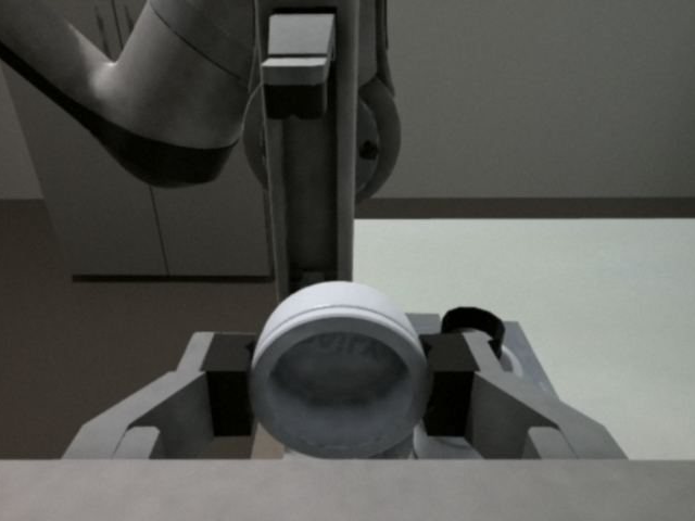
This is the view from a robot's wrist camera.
Q: Is it point x=127, y=15 or point x=192, y=411 that's farther from the camera?
1: point x=192, y=411 2: point x=127, y=15
A: 2
Q: please estimate depth for point x=174, y=203
1: 187.8 cm 2: 118.4 cm
A: 1
Q: Point x=155, y=487 is it farther from camera than point x=251, y=377?
1: No 2: Yes
A: 1
Q: Which one's further back, point x=131, y=375 or point x=113, y=415?
1: point x=113, y=415 2: point x=131, y=375
A: 2
Q: How much distance lies between point x=192, y=411 and point x=131, y=375, point to point?
1: 85.2 cm 2: 166.9 cm
A: 2
